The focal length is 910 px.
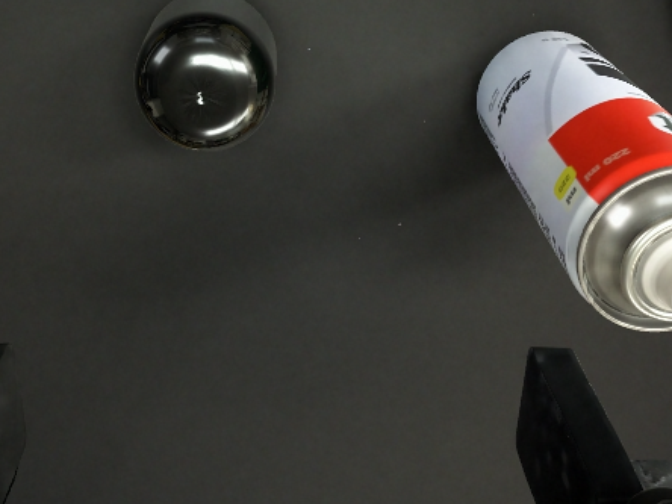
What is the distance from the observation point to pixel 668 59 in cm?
37.7

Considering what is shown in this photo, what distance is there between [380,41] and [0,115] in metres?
0.16

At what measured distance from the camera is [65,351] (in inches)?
16.71

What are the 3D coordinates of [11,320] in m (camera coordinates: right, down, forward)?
(-0.150, 0.032, 0.415)

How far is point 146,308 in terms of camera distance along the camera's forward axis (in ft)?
1.36

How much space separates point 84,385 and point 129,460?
5.0 centimetres

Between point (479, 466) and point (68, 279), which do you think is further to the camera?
point (479, 466)

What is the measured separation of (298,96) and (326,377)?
140 mm

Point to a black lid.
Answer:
(199, 46)

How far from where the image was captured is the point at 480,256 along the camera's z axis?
413 mm

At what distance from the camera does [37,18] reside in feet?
1.16

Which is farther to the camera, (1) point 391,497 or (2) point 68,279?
(1) point 391,497

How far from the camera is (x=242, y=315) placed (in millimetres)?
421

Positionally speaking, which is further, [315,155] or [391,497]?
[391,497]

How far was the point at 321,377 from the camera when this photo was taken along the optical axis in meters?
0.44

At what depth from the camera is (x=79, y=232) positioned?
0.40 metres

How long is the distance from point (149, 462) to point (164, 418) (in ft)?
0.10

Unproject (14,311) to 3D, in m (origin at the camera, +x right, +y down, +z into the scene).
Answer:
(-0.148, 0.027, 0.413)
